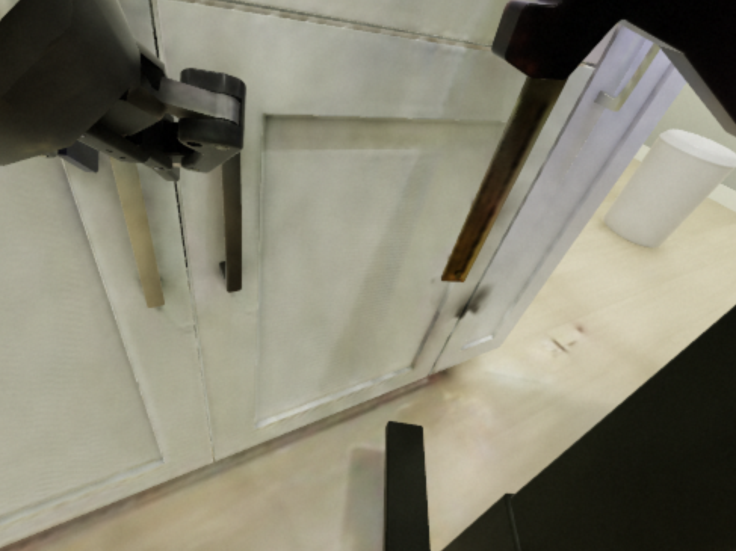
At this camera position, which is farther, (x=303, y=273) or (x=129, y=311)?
(x=303, y=273)

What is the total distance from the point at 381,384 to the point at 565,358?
0.655m

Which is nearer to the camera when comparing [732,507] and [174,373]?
[732,507]

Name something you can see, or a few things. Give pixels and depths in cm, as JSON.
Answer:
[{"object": "bin", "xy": [635, 210], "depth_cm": 166.9}, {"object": "narrow door", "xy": [626, 121], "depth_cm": 52.9}]

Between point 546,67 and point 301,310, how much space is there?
14.00 inches

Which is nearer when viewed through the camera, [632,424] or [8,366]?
[632,424]

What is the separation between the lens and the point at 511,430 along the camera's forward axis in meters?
0.848

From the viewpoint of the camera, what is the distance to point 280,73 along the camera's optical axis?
10.33 inches

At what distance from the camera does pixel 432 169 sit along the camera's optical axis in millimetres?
406

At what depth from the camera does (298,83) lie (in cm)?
27.3

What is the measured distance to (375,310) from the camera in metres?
0.532

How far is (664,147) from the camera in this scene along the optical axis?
155.1 centimetres

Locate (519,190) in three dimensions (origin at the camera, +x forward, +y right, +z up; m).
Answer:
(0.497, 0.197, 0.109)

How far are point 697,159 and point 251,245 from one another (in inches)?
71.82

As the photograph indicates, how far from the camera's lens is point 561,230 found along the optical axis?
0.651m

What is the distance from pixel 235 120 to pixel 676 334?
1.584 m

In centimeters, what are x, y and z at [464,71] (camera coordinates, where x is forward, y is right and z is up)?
(33.4, 8.4, 17.6)

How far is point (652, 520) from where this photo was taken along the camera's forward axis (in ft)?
0.560
